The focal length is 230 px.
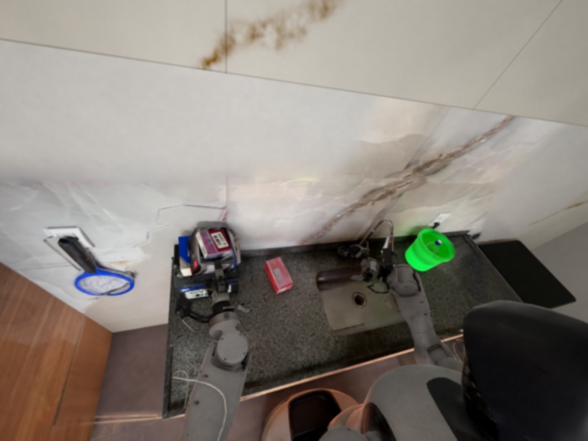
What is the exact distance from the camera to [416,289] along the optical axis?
861 mm

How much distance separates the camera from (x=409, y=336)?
103.1 centimetres

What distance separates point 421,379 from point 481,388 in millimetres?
193

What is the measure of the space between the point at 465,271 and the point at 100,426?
7.282 ft

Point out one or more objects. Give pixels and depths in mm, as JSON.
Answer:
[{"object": "green bucket", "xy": [418, 249], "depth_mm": 1213}, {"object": "wall socket", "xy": [58, 233], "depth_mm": 708}, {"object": "chrome tap", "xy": [388, 244], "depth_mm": 947}, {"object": "red carton", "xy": [278, 275], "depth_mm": 1007}]

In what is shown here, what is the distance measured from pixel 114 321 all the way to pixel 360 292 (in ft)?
4.797

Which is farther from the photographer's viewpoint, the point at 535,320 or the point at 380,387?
the point at 380,387

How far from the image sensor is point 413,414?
455mm

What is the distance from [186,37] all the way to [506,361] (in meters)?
0.734

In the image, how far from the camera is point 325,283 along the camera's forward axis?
48.81 inches

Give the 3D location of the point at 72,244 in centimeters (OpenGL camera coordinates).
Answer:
(-69.4, -7.6, -72.1)

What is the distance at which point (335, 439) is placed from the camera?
44.1 cm

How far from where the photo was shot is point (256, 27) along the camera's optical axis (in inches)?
16.93

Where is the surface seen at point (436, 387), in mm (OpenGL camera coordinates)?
(309, -361, -499)

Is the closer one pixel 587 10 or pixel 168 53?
pixel 168 53

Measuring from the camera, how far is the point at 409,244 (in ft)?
4.577

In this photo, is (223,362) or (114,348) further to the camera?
(114,348)

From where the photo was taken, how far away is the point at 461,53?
561 millimetres
